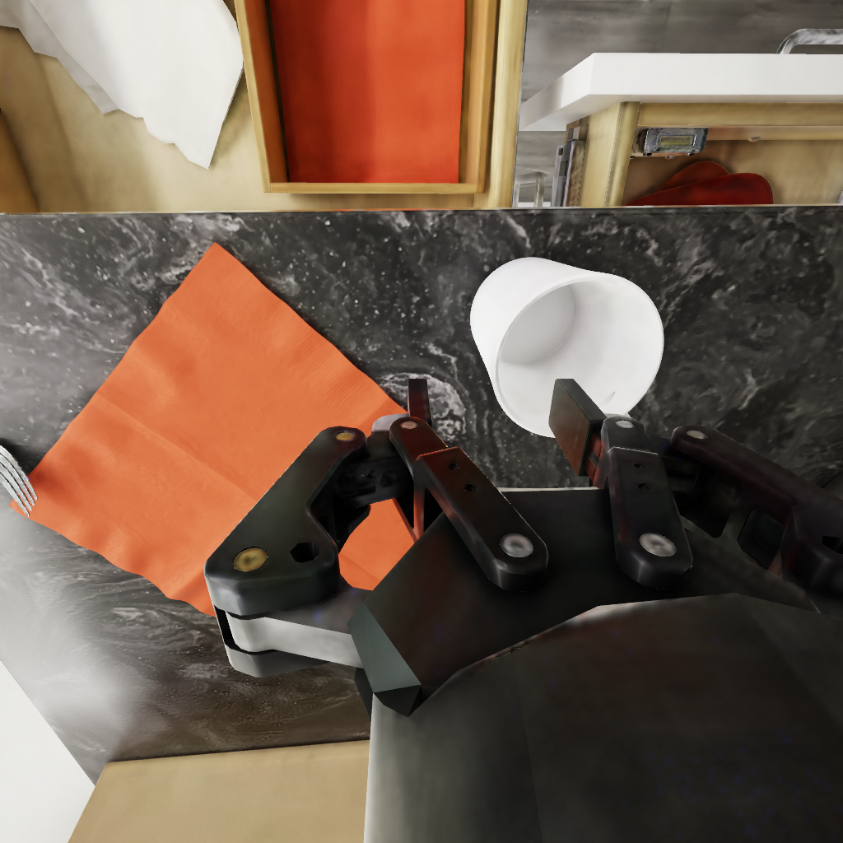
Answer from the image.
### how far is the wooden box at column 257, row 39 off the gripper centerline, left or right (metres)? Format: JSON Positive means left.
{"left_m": 0.125}

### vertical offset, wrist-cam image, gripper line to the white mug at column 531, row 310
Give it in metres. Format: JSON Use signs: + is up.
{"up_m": 0.015}

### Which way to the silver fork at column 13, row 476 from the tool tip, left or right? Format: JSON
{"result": "left"}

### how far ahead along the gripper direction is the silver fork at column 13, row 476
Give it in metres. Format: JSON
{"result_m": 0.074}

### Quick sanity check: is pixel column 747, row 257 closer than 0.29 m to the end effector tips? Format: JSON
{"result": true}

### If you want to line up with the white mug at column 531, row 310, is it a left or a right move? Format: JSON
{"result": "right"}

